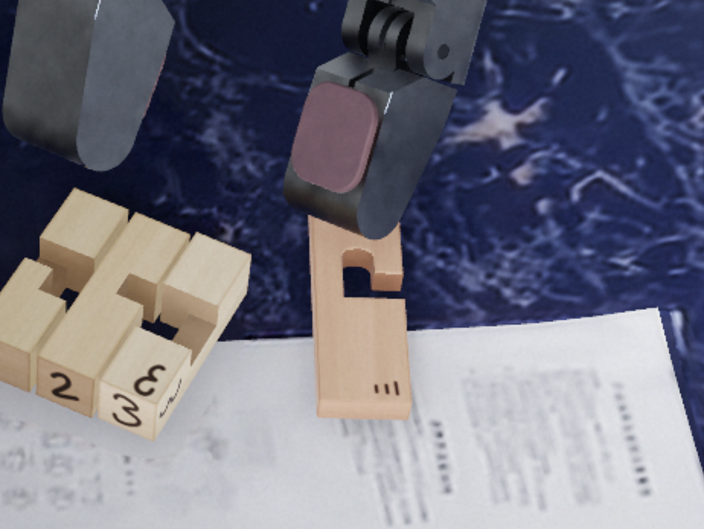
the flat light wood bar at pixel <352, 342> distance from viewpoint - 761 mm
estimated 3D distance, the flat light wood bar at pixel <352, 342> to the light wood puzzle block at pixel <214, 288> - 45 mm
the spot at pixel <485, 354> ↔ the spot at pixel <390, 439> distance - 45 mm
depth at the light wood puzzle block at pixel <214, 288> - 757 mm
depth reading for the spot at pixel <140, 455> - 740 mm
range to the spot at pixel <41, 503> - 725 mm
